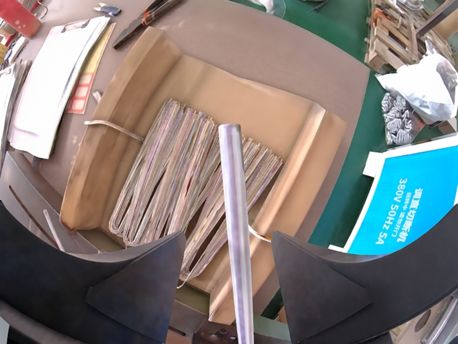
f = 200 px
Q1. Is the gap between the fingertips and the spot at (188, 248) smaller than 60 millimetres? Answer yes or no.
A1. no

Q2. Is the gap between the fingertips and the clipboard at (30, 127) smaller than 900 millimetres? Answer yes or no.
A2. yes

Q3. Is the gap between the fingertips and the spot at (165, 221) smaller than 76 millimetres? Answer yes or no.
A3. no

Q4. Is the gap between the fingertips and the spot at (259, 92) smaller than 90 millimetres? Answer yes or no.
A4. no

